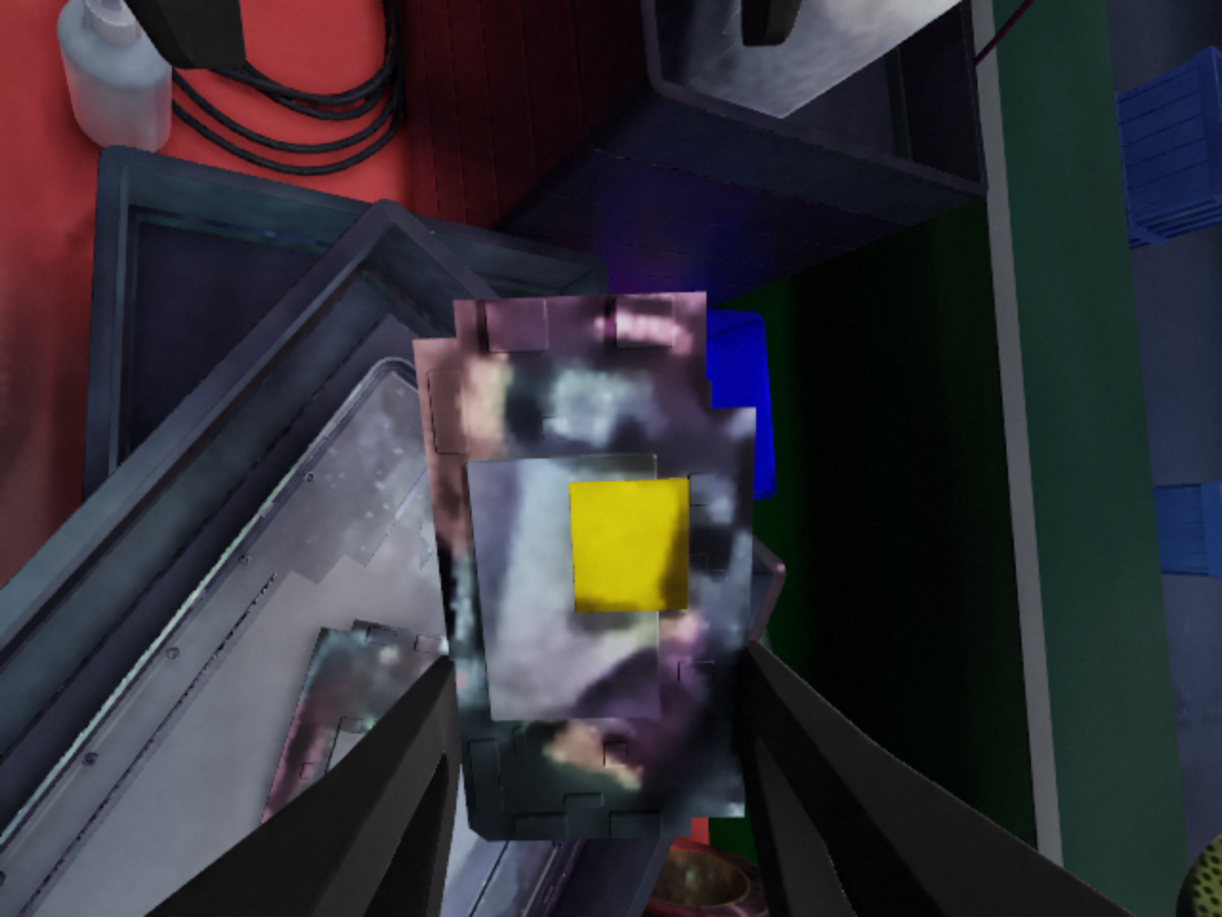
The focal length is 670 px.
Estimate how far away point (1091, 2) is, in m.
1.09
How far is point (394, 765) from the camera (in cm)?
7.6
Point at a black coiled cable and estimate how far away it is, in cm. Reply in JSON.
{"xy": [283, 94], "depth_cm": 38.0}
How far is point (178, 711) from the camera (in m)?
0.19
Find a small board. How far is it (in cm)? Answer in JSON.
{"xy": [587, 730], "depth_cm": 10.9}
